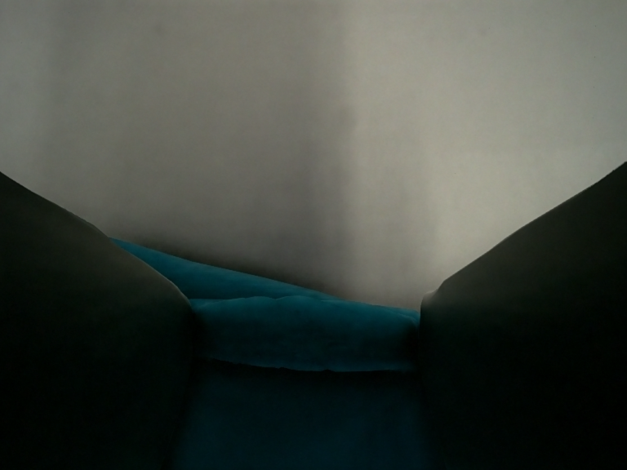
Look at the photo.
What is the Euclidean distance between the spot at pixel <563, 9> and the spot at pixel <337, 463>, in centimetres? roughly 10.6 centimetres
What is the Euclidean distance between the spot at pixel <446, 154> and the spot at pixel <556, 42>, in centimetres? roughly 3.6 centimetres
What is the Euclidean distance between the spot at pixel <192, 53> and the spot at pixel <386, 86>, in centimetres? roughly 4.1 centimetres
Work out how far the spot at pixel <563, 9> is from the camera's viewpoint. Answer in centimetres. 13.3 centimetres or so.
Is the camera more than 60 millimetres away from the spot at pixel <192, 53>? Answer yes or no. yes
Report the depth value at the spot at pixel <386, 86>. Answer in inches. Estimated at 5.0 inches.
